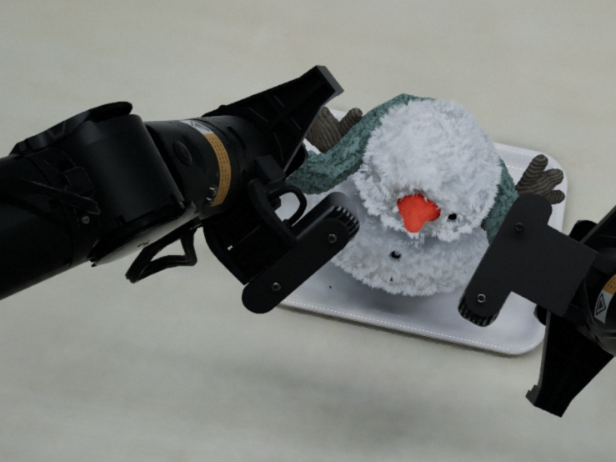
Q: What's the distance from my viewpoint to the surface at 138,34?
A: approximately 93.5 cm
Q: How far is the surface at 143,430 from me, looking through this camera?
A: approximately 77.4 cm
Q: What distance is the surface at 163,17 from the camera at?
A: approximately 94.4 cm
